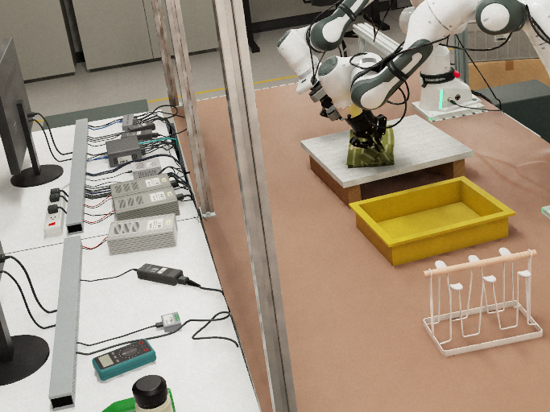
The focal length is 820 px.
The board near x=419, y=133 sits 2.7 meters from the camera.
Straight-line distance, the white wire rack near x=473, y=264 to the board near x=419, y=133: 1.0 meters.
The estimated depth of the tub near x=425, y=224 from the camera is 2.4 meters.
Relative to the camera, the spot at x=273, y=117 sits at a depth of 3.4 meters.
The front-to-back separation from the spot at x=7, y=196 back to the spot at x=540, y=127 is 1.2 meters.
